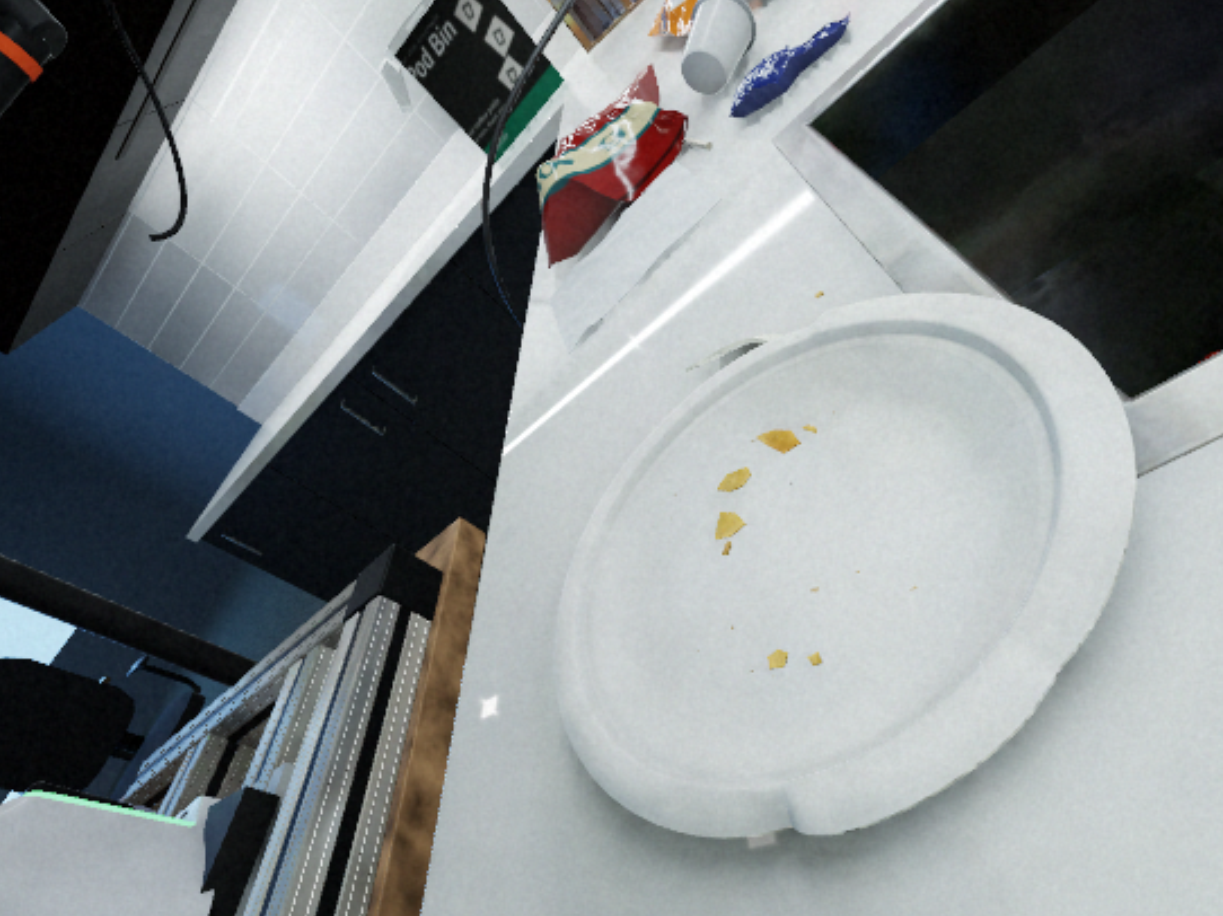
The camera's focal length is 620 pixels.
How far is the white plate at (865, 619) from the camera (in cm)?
13.0
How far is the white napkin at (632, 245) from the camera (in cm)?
37.1
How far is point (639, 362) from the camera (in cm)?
29.3
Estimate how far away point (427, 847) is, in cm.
31.4
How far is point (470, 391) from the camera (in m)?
1.562
